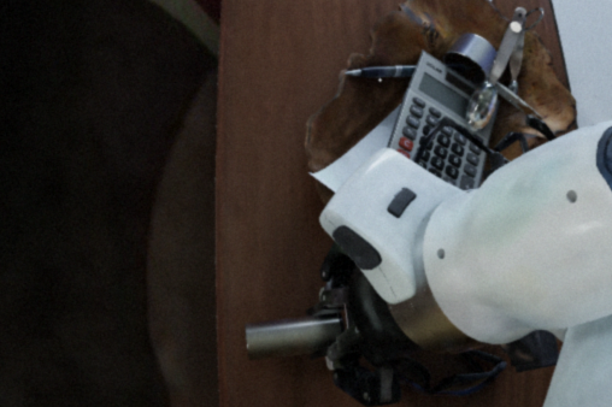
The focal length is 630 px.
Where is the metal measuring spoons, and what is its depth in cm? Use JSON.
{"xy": [476, 114], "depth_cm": 60.1}
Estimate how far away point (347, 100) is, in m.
0.588
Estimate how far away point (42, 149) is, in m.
0.962
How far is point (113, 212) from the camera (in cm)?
96.7
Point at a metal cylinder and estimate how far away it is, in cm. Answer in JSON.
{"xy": [293, 340], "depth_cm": 51.1}
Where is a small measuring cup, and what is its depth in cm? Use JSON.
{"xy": [477, 45], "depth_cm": 59.8}
